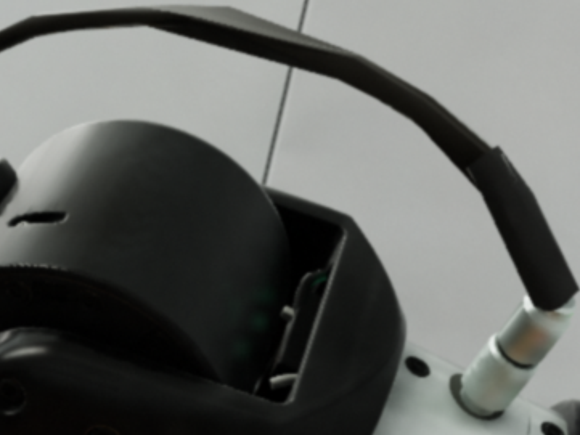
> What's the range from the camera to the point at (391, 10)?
Approx. 0.930 m
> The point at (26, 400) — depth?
Approx. 0.230 m
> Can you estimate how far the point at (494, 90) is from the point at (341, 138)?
Approx. 0.108 m
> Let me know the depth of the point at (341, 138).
Approx. 0.925 m
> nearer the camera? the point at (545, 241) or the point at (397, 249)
The point at (545, 241)
